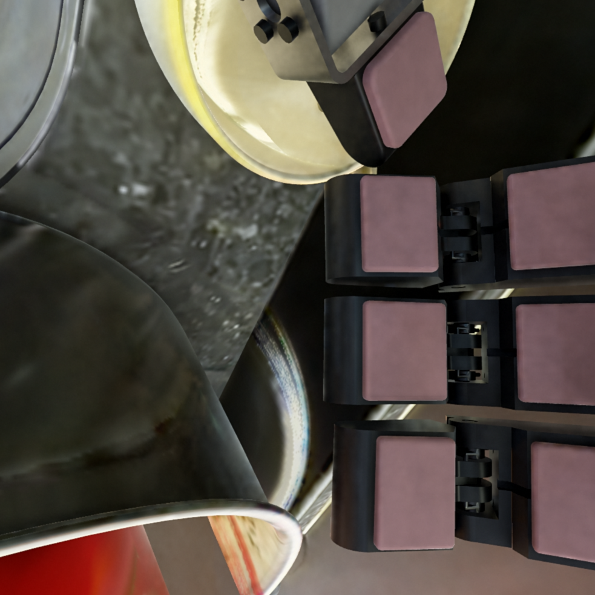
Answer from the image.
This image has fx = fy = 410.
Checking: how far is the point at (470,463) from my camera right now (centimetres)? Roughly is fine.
10
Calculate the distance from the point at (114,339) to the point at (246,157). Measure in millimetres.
64
